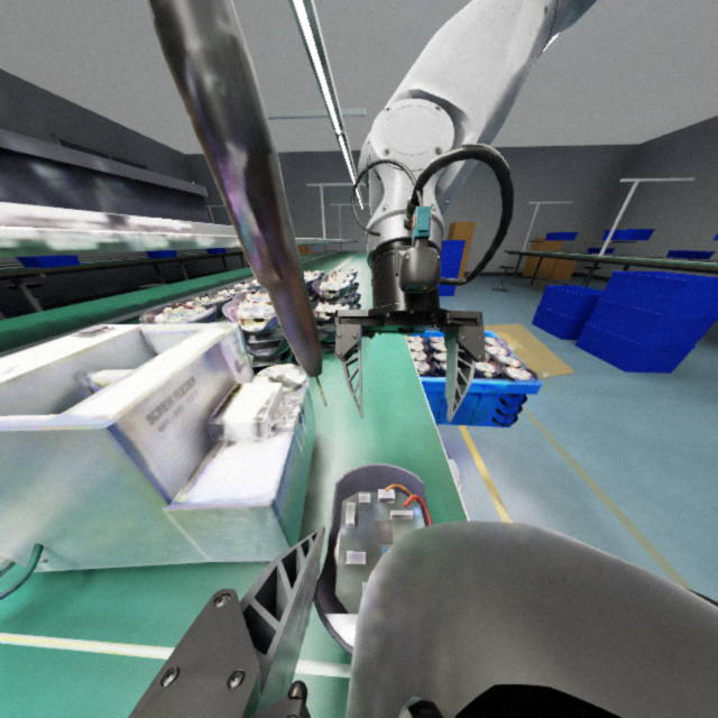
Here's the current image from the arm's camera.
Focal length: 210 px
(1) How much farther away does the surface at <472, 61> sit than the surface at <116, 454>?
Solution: roughly 93 mm
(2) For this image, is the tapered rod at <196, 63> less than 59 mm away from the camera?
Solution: no
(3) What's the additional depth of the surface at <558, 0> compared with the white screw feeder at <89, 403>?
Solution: roughly 101 mm
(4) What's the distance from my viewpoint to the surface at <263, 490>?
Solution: roughly 131 mm
